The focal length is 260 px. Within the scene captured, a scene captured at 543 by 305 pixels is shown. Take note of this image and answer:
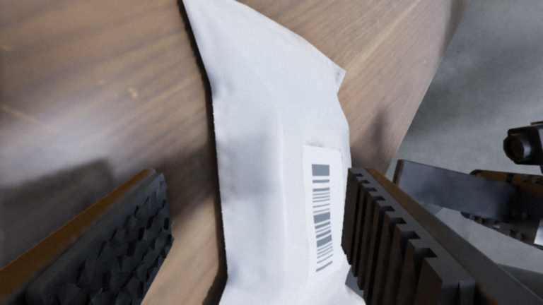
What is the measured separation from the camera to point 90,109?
88 millimetres

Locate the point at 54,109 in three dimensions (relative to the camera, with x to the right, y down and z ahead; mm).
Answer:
(-68, -14, 81)

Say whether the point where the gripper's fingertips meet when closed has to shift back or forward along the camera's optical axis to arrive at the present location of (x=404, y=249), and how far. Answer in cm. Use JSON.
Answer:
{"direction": "back", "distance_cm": 2.9}

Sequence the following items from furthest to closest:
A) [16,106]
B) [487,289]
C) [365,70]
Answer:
1. [365,70]
2. [16,106]
3. [487,289]

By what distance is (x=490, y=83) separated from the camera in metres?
0.842

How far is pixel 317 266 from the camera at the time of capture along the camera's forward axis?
121 mm

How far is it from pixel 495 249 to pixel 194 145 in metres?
1.630

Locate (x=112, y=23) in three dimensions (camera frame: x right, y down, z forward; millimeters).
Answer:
(-57, -46, 93)

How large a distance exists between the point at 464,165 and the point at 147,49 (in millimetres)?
1281

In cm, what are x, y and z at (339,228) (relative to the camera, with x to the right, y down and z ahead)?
(3.6, 4.0, 13.7)

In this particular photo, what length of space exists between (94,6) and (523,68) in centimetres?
108.5

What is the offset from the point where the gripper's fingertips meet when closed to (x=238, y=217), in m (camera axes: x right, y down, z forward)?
(-0.011, 0.013, 0.042)

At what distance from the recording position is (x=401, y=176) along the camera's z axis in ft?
0.546

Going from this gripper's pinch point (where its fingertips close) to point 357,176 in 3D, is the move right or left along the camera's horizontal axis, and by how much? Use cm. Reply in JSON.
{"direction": "right", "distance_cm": 2.4}

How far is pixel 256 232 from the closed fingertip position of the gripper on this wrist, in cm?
4.4

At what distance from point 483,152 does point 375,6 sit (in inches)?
40.75

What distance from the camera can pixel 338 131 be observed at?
5.42 inches

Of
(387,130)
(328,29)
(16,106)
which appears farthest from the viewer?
(387,130)

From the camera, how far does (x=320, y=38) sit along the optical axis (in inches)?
7.17

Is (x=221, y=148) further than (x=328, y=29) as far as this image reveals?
No

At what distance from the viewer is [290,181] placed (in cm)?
11.2

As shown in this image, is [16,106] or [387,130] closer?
[16,106]

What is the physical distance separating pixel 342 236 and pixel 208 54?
8.7 cm

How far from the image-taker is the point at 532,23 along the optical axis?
0.706 metres

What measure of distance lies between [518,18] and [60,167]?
1054 mm

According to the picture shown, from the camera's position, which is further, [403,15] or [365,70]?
[403,15]

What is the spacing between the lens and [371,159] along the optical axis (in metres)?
0.235
